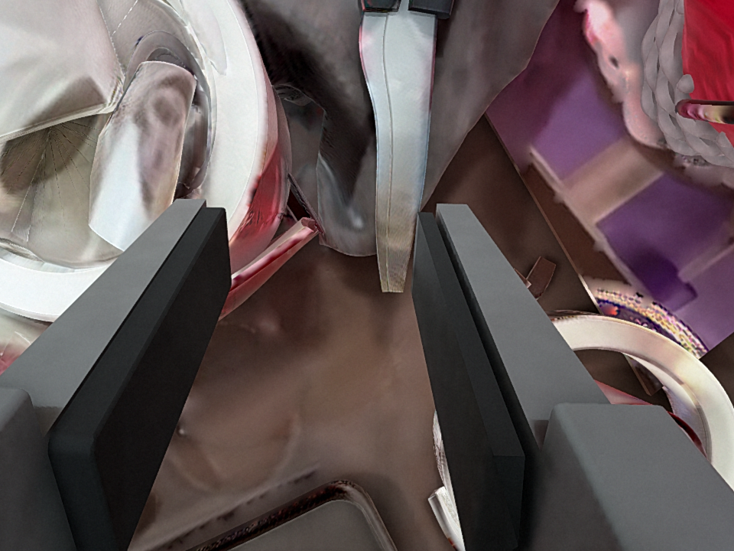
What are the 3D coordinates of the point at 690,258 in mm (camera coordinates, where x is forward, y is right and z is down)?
(215, 120, -6)

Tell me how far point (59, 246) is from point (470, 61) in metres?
0.131

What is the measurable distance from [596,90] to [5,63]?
191mm

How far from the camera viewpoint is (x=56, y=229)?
0.141 metres

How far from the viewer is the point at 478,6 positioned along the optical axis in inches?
6.92

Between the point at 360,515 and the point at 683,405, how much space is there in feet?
0.418

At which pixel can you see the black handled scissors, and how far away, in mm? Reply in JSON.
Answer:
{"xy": [383, 48], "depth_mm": 160}

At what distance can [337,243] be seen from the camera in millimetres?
188

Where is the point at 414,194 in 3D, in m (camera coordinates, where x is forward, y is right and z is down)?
(0.160, 0.013, -0.023)

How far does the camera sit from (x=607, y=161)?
213 millimetres

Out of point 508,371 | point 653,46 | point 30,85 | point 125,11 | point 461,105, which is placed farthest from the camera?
point 653,46

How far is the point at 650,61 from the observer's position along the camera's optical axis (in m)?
0.194

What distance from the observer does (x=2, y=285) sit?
14.5 cm

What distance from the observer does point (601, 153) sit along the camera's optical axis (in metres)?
0.212

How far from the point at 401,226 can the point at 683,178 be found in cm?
12.2

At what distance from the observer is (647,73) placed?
0.195m

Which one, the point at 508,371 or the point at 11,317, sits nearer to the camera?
the point at 508,371

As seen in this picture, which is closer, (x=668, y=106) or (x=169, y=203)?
(x=169, y=203)
